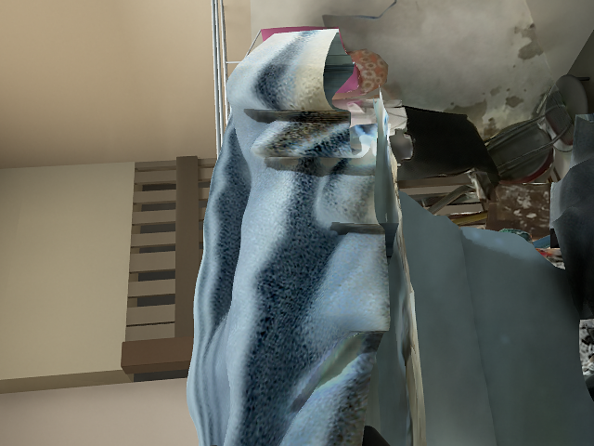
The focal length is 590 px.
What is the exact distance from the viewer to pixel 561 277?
0.754 ft

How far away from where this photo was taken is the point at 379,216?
0.152 metres

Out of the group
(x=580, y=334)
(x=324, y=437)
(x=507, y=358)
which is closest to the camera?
(x=324, y=437)

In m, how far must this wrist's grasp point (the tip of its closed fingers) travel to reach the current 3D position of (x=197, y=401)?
0.021

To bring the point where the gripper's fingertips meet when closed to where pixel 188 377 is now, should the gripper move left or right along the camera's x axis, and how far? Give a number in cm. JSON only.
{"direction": "left", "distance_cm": 2.0}

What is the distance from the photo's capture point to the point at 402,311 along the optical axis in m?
0.110

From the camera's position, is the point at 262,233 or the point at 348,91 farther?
the point at 348,91

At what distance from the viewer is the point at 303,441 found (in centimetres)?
9.0

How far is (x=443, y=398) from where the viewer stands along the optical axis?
16.8 cm

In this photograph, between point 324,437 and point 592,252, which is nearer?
point 324,437

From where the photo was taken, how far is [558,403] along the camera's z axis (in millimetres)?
195

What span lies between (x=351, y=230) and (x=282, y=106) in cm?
3.3

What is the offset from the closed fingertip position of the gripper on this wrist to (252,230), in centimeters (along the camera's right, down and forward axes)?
(-0.7, -4.3, 0.0)

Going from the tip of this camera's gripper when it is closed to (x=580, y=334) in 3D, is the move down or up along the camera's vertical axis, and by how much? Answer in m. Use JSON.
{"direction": "down", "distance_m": 0.157}

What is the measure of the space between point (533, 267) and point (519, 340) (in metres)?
0.036

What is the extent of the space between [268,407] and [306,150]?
5.2 centimetres

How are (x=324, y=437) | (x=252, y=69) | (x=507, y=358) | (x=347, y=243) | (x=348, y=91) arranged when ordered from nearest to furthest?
(x=324, y=437) → (x=347, y=243) → (x=252, y=69) → (x=507, y=358) → (x=348, y=91)

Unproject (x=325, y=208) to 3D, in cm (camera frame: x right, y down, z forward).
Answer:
(0.5, -0.3, 11.3)

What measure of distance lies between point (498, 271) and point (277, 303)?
0.140m

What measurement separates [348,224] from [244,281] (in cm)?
2.4

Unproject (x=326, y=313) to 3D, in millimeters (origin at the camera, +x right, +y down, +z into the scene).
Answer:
(5, 15, 98)

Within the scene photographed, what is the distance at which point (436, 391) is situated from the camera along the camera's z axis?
16.7cm

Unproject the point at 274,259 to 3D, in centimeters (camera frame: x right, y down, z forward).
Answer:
(-0.4, 0.7, 10.7)

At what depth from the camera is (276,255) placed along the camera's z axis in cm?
10.7

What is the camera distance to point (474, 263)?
0.706 feet

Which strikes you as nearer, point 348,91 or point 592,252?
point 592,252

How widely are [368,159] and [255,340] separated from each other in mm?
49
